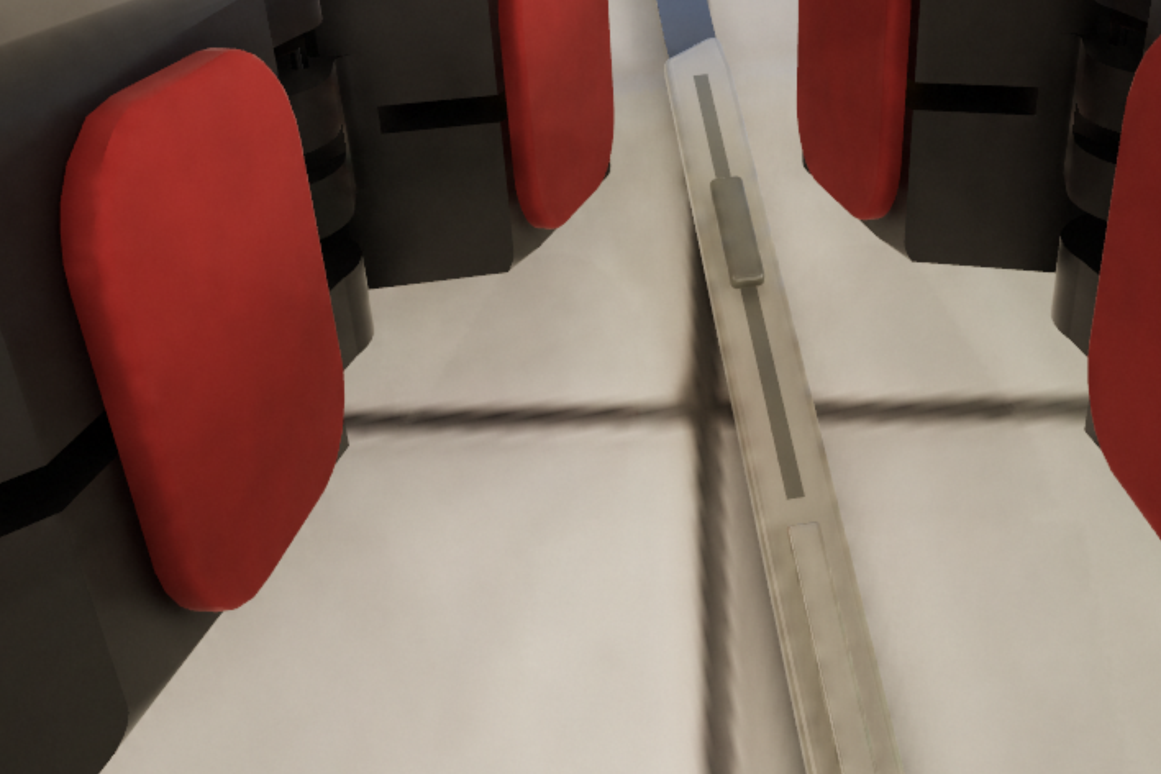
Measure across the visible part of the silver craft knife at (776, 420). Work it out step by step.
Real span ≈ 1.1 cm
Endpoints: (736, 430), (814, 411)
Span in the image = √((814 − 736)² + (430 − 411)²) = 80 px
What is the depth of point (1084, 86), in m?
0.109
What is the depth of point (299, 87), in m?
0.106
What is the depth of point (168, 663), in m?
0.072
